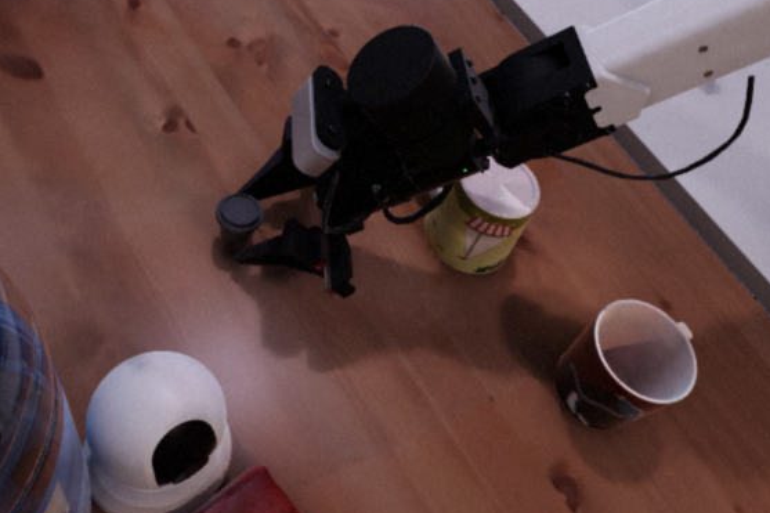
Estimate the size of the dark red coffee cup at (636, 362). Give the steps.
Real span: about 10.5 cm
Edges: (583, 423), (673, 320)
Span in pixels = sqrt((673 - 583)^2 + (423 - 320)^2) = 137 px
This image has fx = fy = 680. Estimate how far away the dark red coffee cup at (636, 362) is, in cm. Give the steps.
Depth = focal length * real span / span in pixels = 680 * 10.5 / 137 = 52.1 cm
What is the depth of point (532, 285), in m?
0.603
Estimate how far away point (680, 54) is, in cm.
40.1
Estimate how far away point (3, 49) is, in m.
0.599
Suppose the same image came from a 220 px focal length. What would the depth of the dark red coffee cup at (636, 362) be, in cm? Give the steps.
Depth = focal length * real span / span in pixels = 220 * 10.5 / 137 = 16.9 cm
